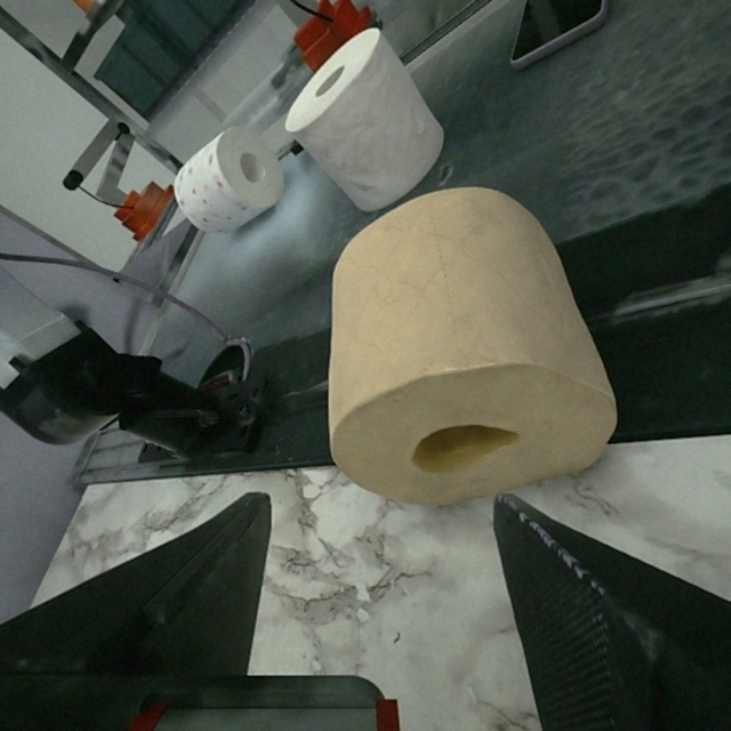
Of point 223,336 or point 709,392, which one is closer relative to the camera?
point 709,392

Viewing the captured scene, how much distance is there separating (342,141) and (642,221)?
0.24 meters

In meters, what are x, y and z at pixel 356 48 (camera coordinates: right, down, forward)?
(-0.007, -0.274, 0.377)

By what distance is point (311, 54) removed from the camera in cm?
74.9

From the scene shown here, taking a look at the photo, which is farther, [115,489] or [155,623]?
[115,489]

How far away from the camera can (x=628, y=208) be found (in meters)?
0.25

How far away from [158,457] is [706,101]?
51.6cm

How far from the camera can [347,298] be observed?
199 millimetres

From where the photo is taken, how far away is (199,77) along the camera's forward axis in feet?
5.06

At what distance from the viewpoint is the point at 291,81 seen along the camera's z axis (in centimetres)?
160.8

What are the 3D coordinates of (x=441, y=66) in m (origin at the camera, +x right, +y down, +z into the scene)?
(0.087, -0.342, 0.499)

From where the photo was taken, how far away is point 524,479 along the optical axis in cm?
20.1

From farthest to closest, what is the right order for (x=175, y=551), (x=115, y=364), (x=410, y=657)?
(x=115, y=364) > (x=410, y=657) > (x=175, y=551)

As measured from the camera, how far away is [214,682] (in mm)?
55

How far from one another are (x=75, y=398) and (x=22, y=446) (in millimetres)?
358

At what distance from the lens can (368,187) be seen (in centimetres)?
40.9

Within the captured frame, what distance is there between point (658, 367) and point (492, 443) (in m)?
0.08
